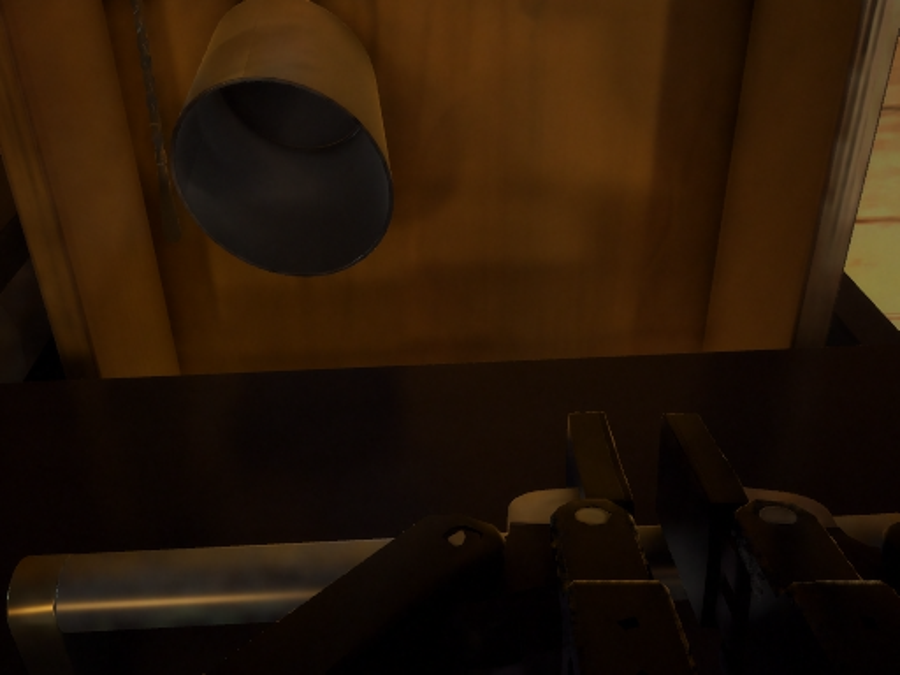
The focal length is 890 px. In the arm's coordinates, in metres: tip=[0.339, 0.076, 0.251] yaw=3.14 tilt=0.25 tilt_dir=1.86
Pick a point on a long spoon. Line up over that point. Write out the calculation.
Long spoon: at (166, 194)
Where the gripper would land: (508, 109)
Offset right in the picture ≈ -0.139 m
Offset up in the picture ≈ -0.027 m
Picture right, in the arm's axes = (cos(yaw), sin(yaw)) = (cos(3.14), sin(3.14)) = (-1.000, 0.002)
Picture up, in the arm's axes = (-sin(yaw), cos(yaw)) = (-0.002, -1.000)
Move = offset right × picture right + offset up × picture up = -0.139 × (-1.000, 0.002) + (-0.027) × (-0.002, -1.000) = (0.139, 0.027) m
Goal = tip + move = (0.339, 0.076) + (0.139, 0.027) = (0.478, 0.103) m
Length of the move = √(0.139² + 0.027²) = 0.142 m
Already lined up (within 0.02 m)? 0.142 ≥ 0.02, so no
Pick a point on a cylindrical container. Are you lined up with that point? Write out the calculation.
Cylindrical container: at (268, 78)
Where the gripper would land: (508, 109)
Offset right in the picture ≈ -0.079 m
Offset up in the picture ≈ 0.039 m
Picture right, in the arm's axes = (cos(yaw), sin(yaw)) = (cos(3.14), sin(3.14)) = (-1.000, 0.002)
Picture up, in the arm's axes = (-sin(yaw), cos(yaw)) = (-0.002, -1.000)
Move = offset right × picture right + offset up × picture up = -0.079 × (-1.000, 0.002) + 0.039 × (-0.002, -1.000) = (0.079, -0.039) m
Goal = tip + move = (0.339, 0.076) + (0.079, -0.039) = (0.418, 0.037) m
Length of the move = √(0.079² + (-0.039)²) = 0.088 m
Lined up (within 0.02 m)? 0.088 ≥ 0.02, so no
